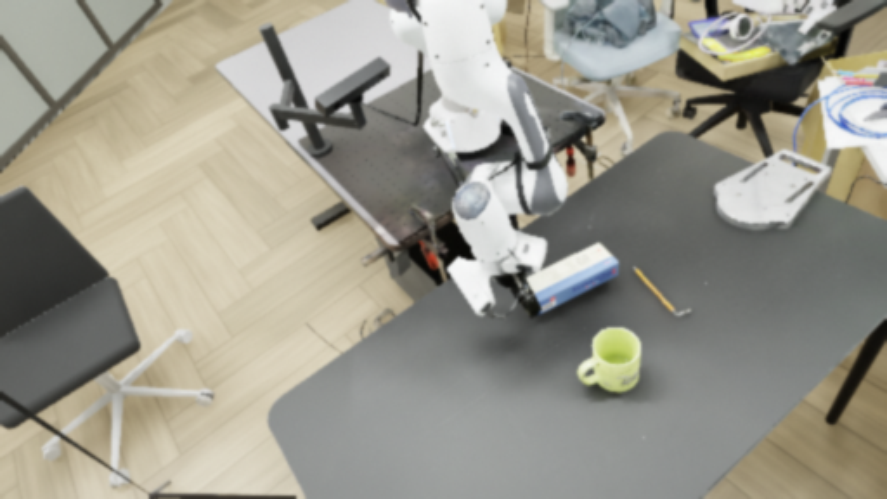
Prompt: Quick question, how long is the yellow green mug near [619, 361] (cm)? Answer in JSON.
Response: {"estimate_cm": 12}

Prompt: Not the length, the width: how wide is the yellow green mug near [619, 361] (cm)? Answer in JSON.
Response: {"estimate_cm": 8}

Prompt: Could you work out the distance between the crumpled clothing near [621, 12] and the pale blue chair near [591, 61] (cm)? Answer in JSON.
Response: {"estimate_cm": 24}

